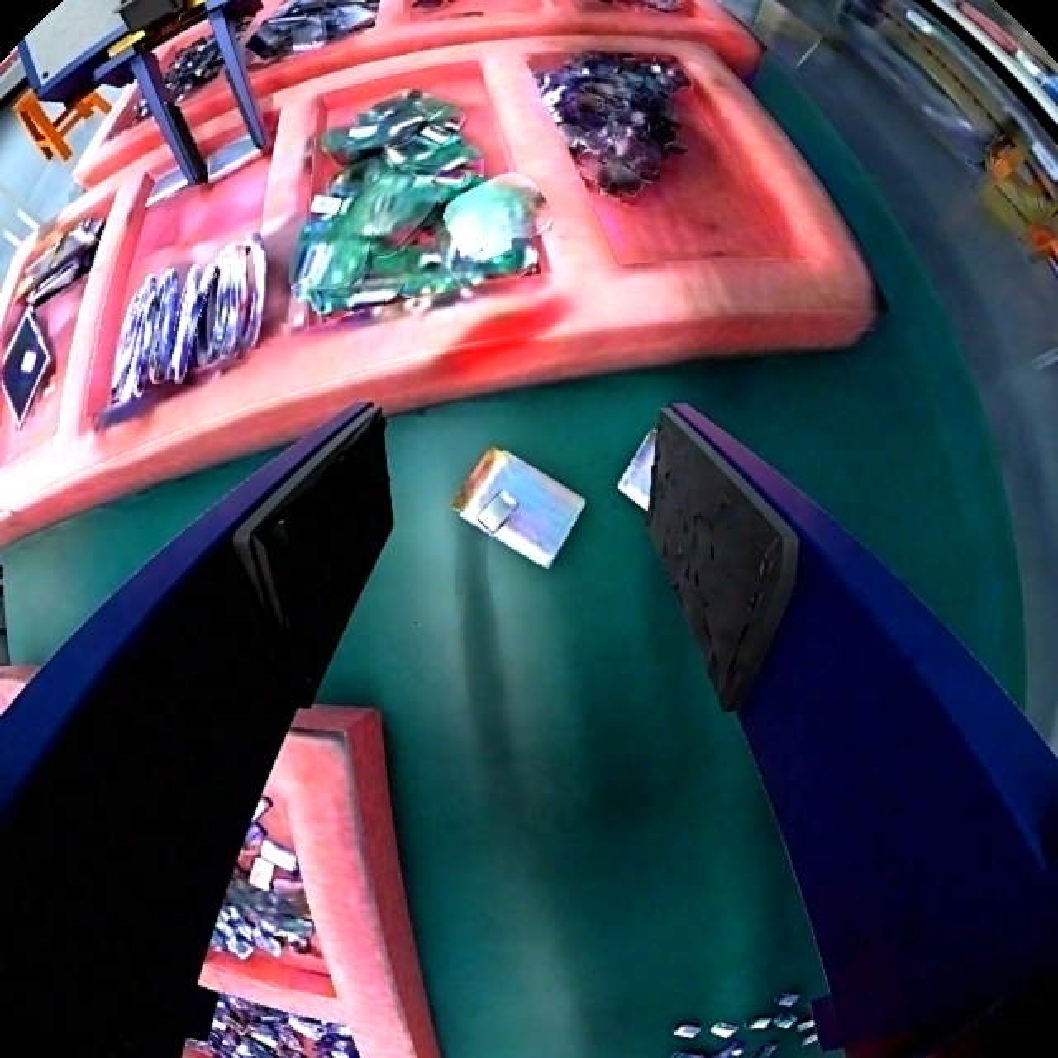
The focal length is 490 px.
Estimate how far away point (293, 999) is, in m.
0.11
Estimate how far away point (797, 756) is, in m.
0.04
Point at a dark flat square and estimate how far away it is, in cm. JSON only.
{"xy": [22, 374], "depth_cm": 15.3}
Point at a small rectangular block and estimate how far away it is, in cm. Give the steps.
Position in the image: (552, 514)
Edge pixels: (471, 476), (567, 535)
Size in pixels = sqrt((567 - 471)^2 + (535 - 476)^2) = 113 px
Real size ≈ 3.9 cm
Depth = focal length * real size / size in pixels = 490 * 3.9 / 113 = 16.9 cm
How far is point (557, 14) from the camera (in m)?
0.18
